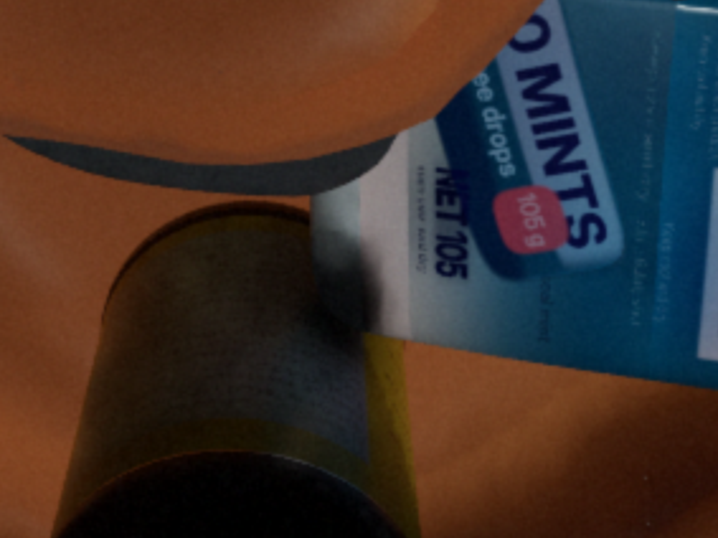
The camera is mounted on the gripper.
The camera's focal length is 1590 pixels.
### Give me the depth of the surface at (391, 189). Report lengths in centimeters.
about 20.9 centimetres

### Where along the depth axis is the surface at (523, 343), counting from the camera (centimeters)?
about 21.2 centimetres

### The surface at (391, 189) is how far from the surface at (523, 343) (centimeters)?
about 2.7 centimetres

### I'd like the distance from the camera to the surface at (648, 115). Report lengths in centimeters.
about 19.3 centimetres

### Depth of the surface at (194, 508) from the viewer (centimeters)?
about 18.3 centimetres

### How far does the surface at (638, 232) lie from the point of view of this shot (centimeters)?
about 19.9 centimetres

